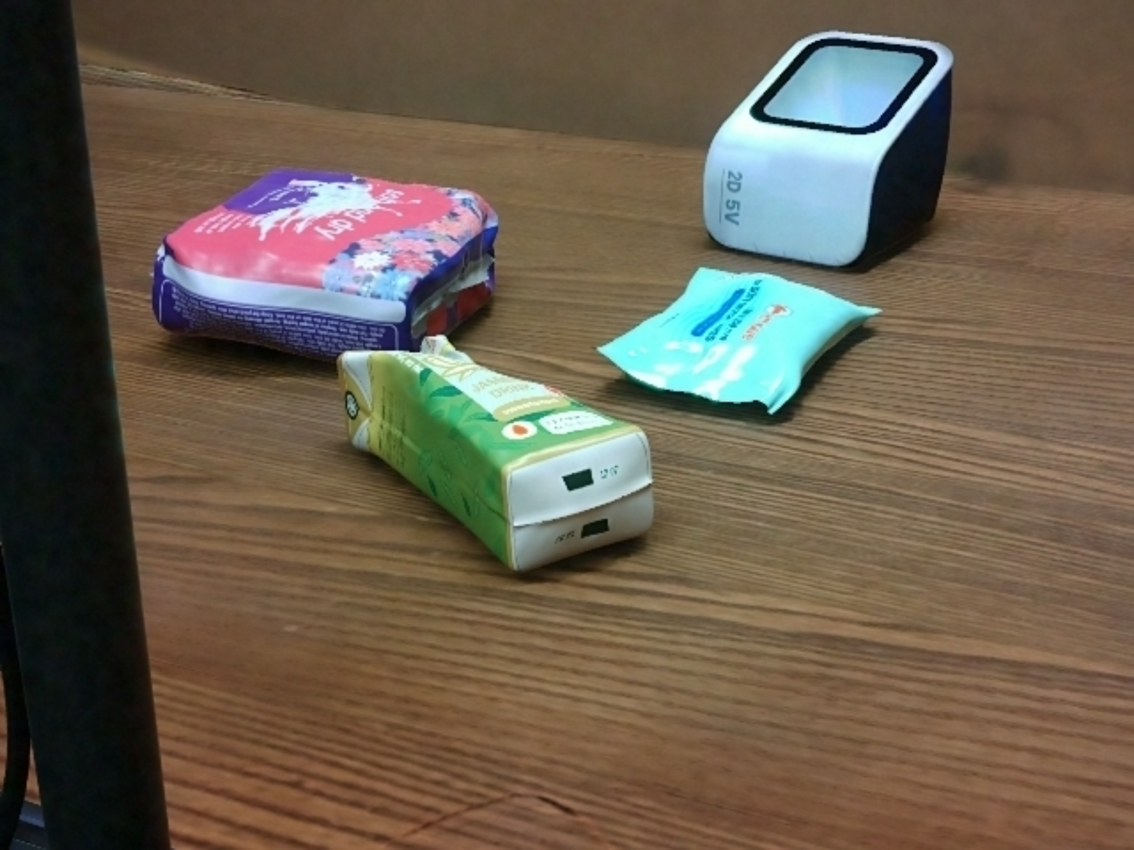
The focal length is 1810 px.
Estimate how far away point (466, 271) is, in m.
0.779
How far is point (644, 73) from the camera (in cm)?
110.1
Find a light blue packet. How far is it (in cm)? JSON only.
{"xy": [752, 358], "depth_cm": 69.7}
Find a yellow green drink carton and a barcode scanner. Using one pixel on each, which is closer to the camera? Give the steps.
Yellow green drink carton: pixel (477, 431), depth ≈ 57.0 cm
Barcode scanner: pixel (886, 114), depth ≈ 86.8 cm
Compare the depths: 57.0 < 86.8
Answer: yellow green drink carton
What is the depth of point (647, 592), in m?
0.557
